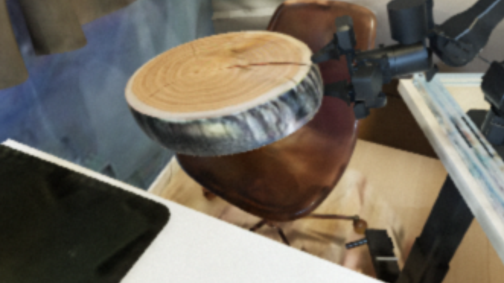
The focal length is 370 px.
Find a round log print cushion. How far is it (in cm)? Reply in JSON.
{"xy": [267, 95], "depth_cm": 58.6}
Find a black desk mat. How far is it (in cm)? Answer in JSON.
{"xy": [46, 241], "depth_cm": 57.2}
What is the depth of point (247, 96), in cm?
58.7
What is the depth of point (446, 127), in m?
0.79
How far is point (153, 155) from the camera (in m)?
1.58
